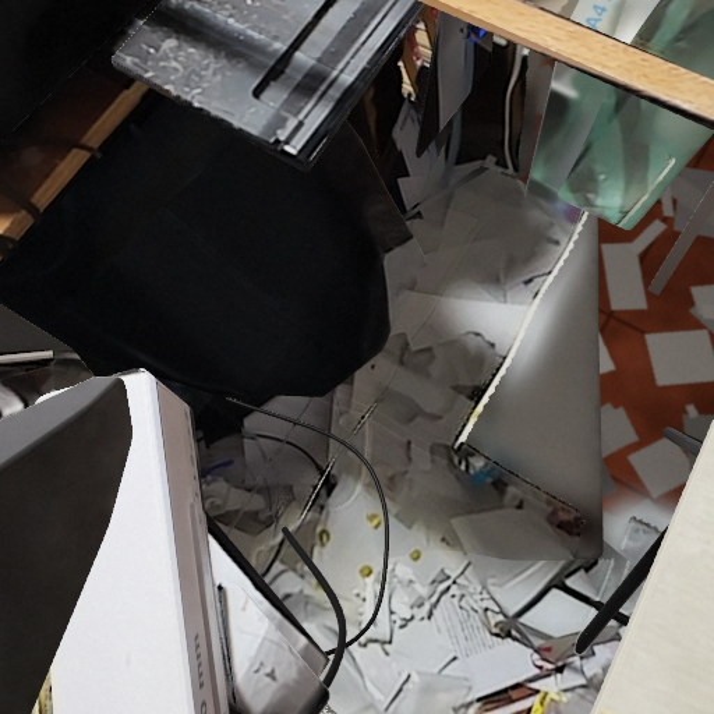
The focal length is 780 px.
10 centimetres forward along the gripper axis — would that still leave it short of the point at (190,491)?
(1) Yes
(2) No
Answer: (1)
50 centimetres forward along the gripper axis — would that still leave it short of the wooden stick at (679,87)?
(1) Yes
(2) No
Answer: (2)
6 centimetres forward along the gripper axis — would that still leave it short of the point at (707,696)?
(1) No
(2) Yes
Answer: (2)
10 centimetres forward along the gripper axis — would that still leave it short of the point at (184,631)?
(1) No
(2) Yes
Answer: (2)
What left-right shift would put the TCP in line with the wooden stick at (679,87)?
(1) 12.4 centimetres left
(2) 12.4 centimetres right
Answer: (2)
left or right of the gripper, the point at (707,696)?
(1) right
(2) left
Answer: (1)
